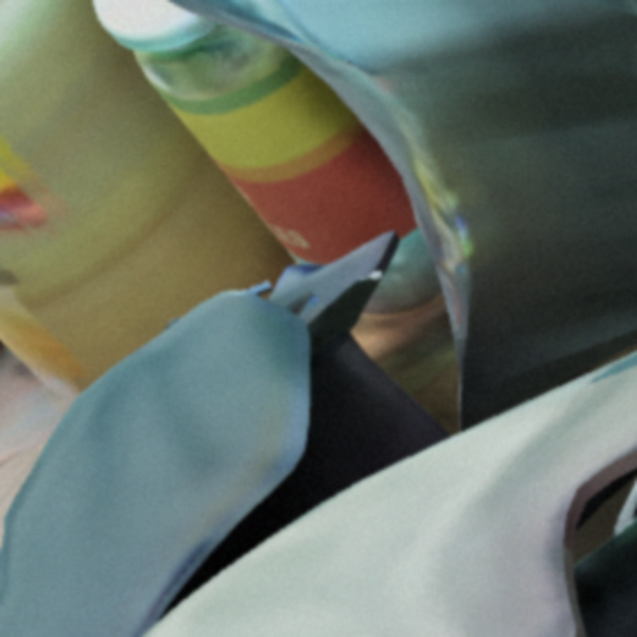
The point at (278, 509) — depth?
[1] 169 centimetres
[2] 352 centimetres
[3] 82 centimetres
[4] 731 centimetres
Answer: 3
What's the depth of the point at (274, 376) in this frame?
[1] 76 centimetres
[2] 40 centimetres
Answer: 1
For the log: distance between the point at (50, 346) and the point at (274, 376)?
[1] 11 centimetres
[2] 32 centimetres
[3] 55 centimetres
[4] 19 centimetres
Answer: 4
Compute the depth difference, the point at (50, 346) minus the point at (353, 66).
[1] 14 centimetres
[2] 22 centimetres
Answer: 2
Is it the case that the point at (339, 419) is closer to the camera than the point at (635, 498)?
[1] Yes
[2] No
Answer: 2
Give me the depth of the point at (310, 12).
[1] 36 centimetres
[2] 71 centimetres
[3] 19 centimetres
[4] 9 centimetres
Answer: 2
